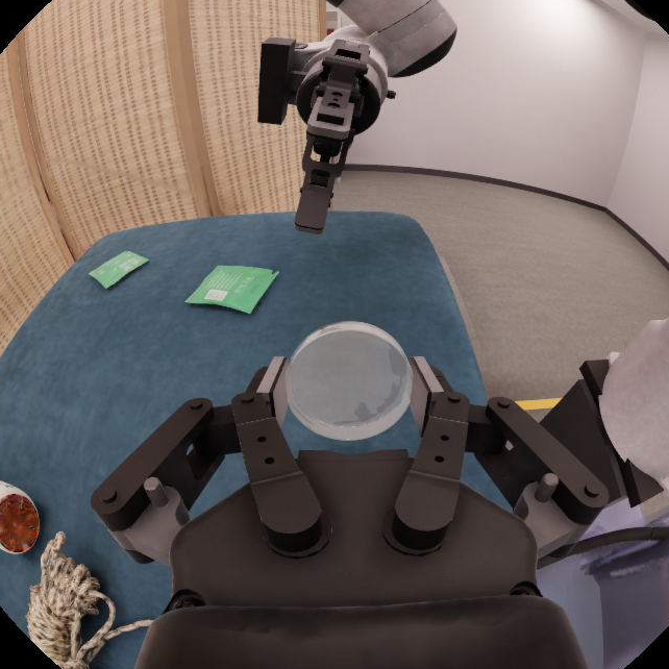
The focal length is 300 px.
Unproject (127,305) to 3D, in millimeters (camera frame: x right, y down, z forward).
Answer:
(-286, -38, 350)

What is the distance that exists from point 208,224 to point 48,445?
446 mm

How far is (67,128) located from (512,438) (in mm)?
973

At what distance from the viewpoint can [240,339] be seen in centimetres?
30.5

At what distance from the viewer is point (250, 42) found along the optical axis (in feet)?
1.57

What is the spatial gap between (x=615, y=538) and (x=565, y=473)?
0.32 m

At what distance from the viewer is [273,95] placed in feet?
0.72

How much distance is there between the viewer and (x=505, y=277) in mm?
1652

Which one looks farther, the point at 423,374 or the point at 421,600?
the point at 423,374

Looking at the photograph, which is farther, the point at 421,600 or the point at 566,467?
the point at 566,467

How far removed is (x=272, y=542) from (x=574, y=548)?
39.2cm

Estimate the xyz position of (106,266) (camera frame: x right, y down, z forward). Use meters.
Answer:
(-0.396, -0.116, 0.414)

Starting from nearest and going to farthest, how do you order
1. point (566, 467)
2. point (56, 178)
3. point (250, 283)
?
point (566, 467), point (250, 283), point (56, 178)

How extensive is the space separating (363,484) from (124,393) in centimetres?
29.0

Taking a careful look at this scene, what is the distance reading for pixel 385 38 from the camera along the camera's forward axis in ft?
0.67

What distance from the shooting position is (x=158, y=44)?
0.35m

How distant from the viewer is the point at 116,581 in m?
0.13

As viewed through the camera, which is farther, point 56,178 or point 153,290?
point 56,178

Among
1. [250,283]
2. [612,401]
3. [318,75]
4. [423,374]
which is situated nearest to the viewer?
[423,374]

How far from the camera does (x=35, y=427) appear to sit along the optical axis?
21.4 cm

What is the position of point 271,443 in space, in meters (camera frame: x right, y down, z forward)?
(-0.017, 0.028, 0.075)

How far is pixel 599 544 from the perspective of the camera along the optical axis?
185 mm

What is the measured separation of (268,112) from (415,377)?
281 mm
